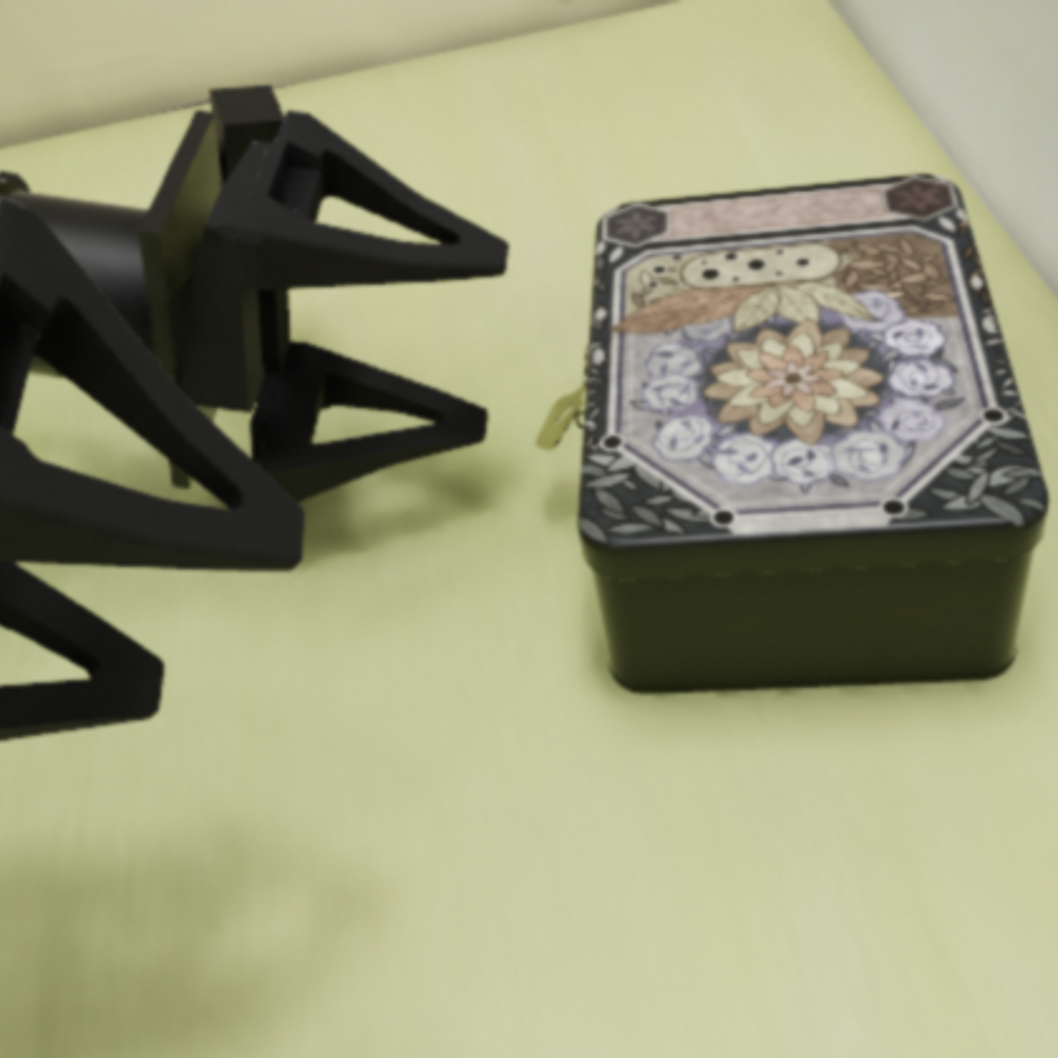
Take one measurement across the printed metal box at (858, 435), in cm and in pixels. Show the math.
Actual size ≈ 12.6 cm
Edges: (582, 462), (1027, 419)
Size in the image = √((1027 - 582)² + (462 - 419)²) = 447 px
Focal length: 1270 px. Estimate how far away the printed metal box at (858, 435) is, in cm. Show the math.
Depth = focal length · actual size / size in the image = 1270 · 12.6 / 447 = 35.8 cm
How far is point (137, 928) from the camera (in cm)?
36.6
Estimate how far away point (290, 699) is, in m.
0.415
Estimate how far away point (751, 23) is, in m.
0.686
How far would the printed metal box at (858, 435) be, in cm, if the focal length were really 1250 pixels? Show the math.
Depth = focal length · actual size / size in the image = 1250 · 12.6 / 447 = 35.2 cm
